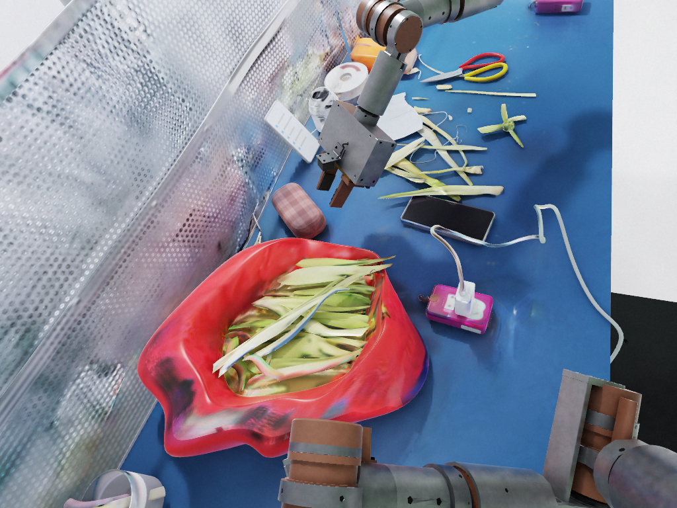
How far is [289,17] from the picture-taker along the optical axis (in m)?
0.901

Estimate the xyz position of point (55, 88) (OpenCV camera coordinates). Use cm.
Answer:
(-36.1, -21.0, 49.8)

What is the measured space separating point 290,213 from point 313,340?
0.305 meters

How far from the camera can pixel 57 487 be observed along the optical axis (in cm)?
59.7

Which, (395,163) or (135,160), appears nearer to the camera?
(135,160)

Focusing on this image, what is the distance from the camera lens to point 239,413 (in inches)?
21.92

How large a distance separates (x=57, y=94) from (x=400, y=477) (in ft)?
1.939

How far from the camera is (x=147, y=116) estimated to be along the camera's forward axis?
626 millimetres

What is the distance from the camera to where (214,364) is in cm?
64.3

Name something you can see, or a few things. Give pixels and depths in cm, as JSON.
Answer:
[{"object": "red plastic bag", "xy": [400, 345], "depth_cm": 59.1}, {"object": "broad palm leaf", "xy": [469, 190], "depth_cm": 79.0}]

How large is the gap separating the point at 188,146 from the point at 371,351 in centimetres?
47.5

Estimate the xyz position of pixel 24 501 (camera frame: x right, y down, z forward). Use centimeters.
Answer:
(-44.9, 35.3, 55.8)

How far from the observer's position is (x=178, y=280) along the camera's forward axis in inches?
28.74

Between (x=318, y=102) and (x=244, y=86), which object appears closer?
(x=244, y=86)

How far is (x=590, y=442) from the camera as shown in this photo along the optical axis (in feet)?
1.285

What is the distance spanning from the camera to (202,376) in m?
0.615

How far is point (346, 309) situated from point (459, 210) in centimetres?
30.4

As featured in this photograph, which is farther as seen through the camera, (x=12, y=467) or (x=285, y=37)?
(x=285, y=37)
